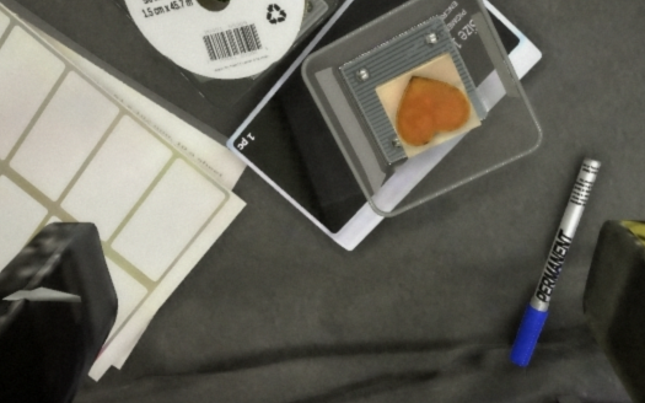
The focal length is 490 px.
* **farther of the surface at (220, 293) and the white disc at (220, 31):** surface at (220, 293)
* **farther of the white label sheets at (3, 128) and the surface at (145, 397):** surface at (145, 397)
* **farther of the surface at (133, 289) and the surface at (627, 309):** surface at (133, 289)
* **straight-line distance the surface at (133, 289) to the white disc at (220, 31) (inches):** 9.5
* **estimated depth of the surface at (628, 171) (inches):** 13.3
